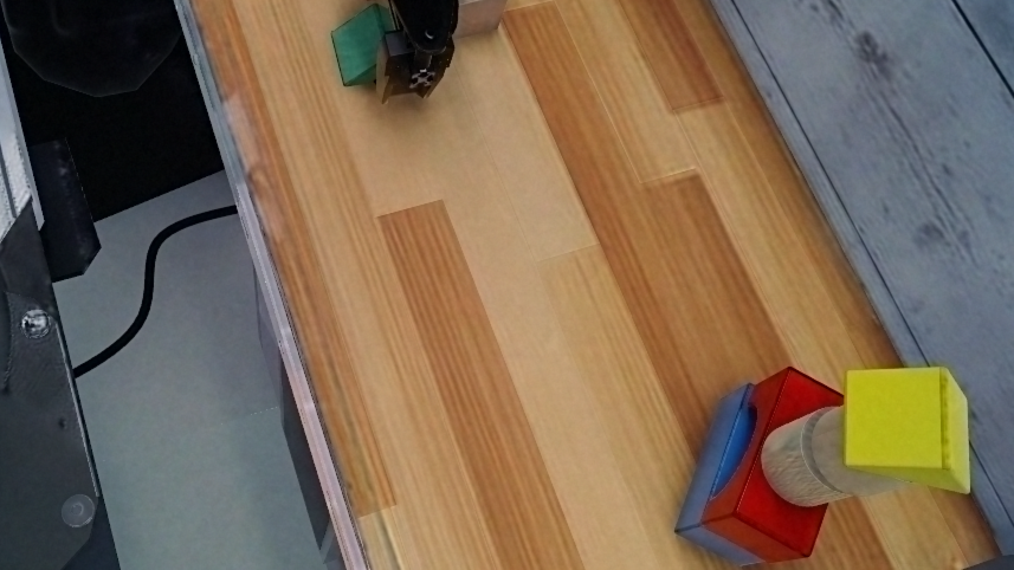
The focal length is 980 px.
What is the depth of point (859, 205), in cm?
42.4
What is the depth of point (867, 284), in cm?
43.3
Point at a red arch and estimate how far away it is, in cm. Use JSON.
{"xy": [768, 515], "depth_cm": 33.3}
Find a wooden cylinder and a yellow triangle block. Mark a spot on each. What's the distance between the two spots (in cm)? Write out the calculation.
Wooden cylinder: at (796, 455), depth ≈ 31.6 cm
Yellow triangle block: at (927, 422), depth ≈ 27.1 cm
Offset across the image ≈ 2.7 cm
Depth offset = 31.6 - 27.1 = 4.5 cm
Distance = sqrt(offset across the image^2 + depth offset^2) = sqrt(2.7^2 + 4.5^2) = 5.2 cm
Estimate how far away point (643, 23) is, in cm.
48.0
